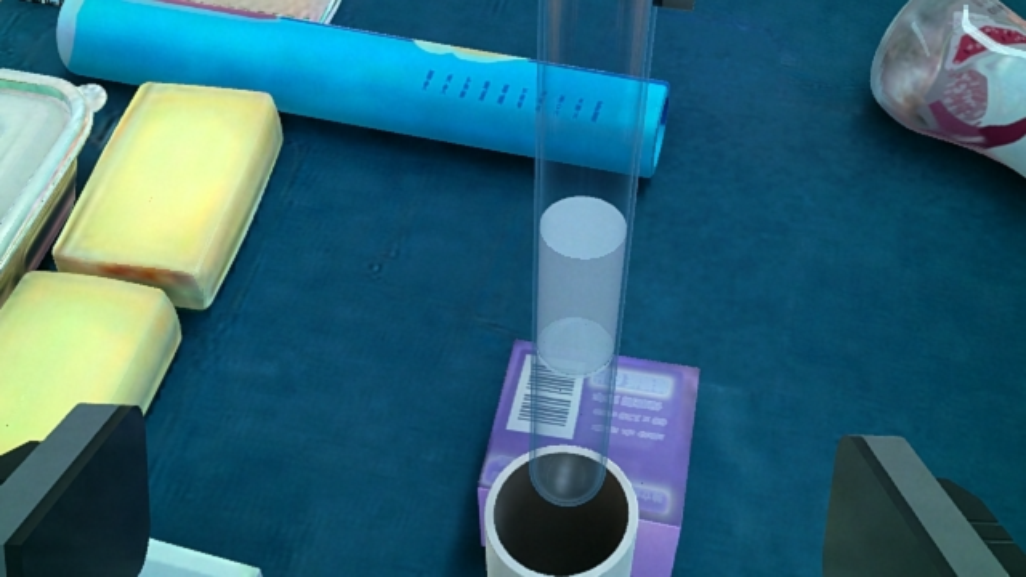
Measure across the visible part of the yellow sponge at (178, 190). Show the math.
True size ≈ 7.5 cm
Endpoints: (101, 154), (250, 223)
Size in pixels = √((250 − 101)² + (223 − 154)²) = 164 px
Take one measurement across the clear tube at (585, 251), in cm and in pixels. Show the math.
True size ≈ 2.0 cm
Endpoints: (533, 248), (629, 254)
Size in pixels = √((629 − 533)² + (254 − 248)²) = 96 px
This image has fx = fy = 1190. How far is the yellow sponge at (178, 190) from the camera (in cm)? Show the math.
Depth = focal length × true size / size in pixels = 1190 × 7.5 / 164 = 54.4 cm
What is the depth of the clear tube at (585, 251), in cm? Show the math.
Depth = focal length × true size / size in pixels = 1190 × 2.0 / 96 = 24.8 cm
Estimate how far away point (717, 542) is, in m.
0.44
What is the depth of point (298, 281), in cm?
52.6
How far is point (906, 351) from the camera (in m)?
0.50
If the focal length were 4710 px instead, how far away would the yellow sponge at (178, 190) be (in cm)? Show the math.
Depth = focal length × true size / size in pixels = 4710 × 7.5 / 164 = 215.4 cm
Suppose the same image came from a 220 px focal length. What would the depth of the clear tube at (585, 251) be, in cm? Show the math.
Depth = focal length × true size / size in pixels = 220 × 2.0 / 96 = 4.6 cm
